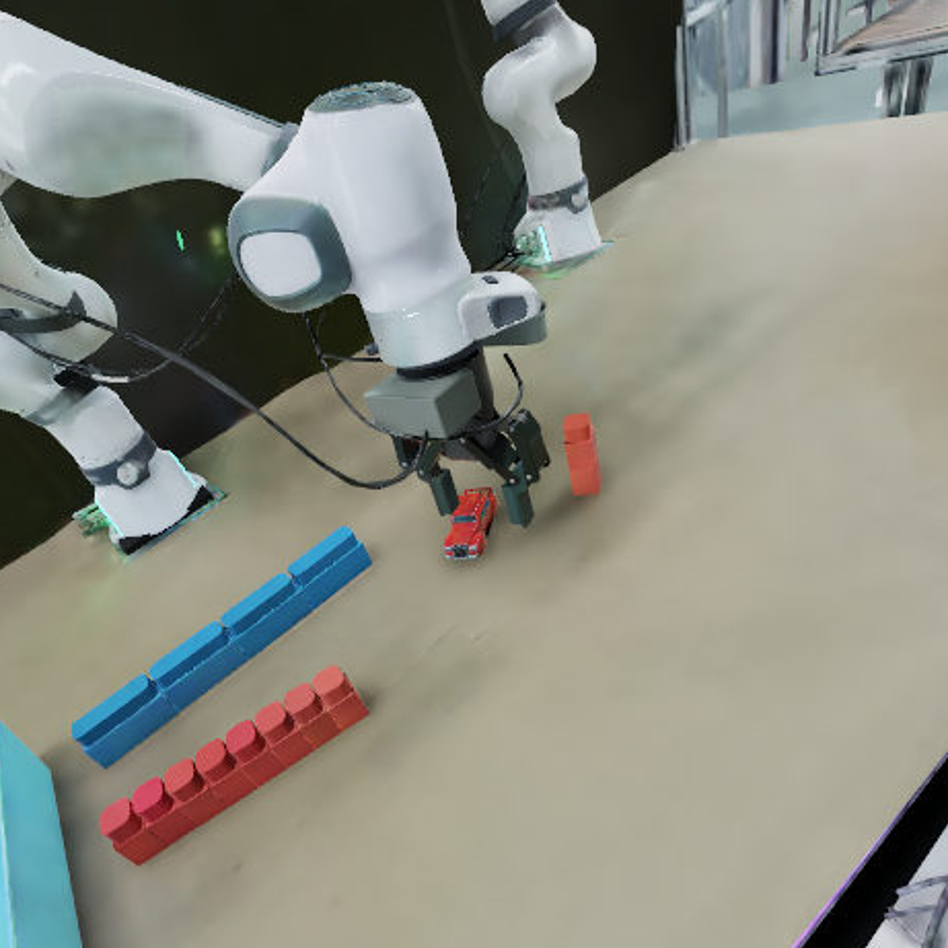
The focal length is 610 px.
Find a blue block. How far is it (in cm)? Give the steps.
Location: (243, 622)
Edge pixels: (233, 639), (297, 590)
Size in the image = sqrt((297 - 233)^2 + (639 - 590)^2) = 81 px
Real size: about 9.3 cm
Depth = focal length * real size / size in the image = 610 * 9.3 / 81 = 70.0 cm
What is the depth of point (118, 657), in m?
0.828
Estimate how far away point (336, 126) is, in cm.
38.2
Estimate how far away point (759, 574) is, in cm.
58.6
